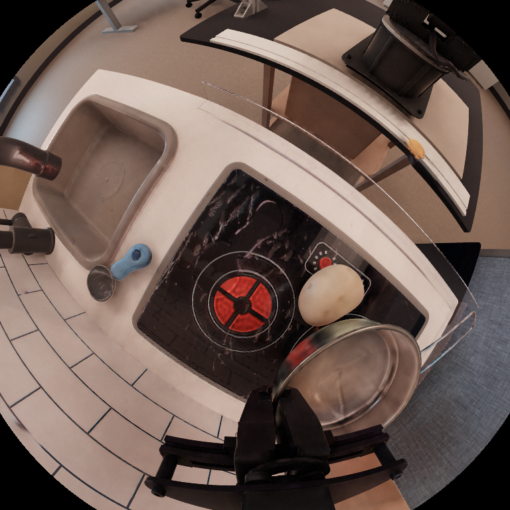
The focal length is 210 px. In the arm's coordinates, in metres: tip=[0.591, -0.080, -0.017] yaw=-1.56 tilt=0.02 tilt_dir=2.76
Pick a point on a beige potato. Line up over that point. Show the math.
Beige potato: pixel (323, 293)
Going straight down, the gripper lands at: (266, 344)
Error right in the picture ≈ 0.038 m
Error up in the picture ≈ 0.056 m
Picture right, in the arm's axes = (cos(yaw), sin(yaw)) = (cos(-1.56), sin(-1.56)) = (0.011, -1.000)
Picture up, in the arm's axes = (-sin(yaw), cos(yaw)) = (1.000, 0.011)
Move = error right · picture right + error up · picture up = 0.038 · (0.011, -1.000) + 0.056 · (1.000, 0.011) = (0.056, -0.037) m
Goal = tip + move = (0.591, -0.080) + (0.056, -0.037) = (0.647, -0.117) m
Length of the move = √(0.056² + (-0.037)²) = 0.067 m
Lined up before moving (within 0.02 m)? 0.067 ≥ 0.02, so no
